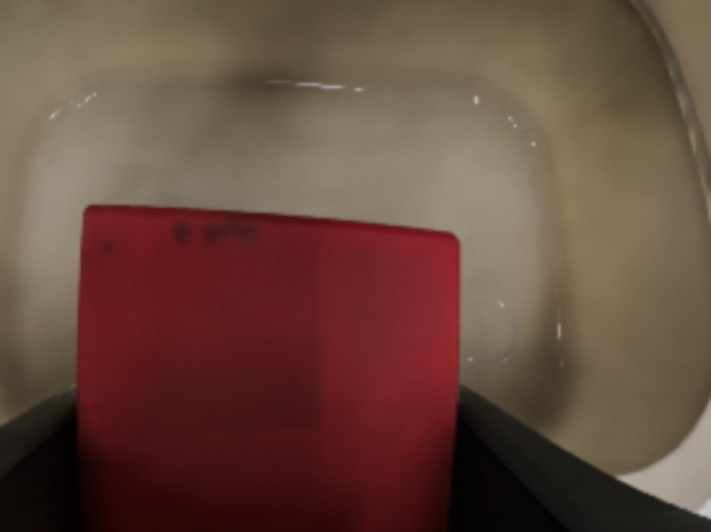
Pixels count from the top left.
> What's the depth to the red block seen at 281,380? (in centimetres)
6.3 centimetres.
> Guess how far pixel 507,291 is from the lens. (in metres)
0.294 metres.
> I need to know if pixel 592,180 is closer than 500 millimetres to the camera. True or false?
True.
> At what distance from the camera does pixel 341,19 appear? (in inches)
10.6 inches.
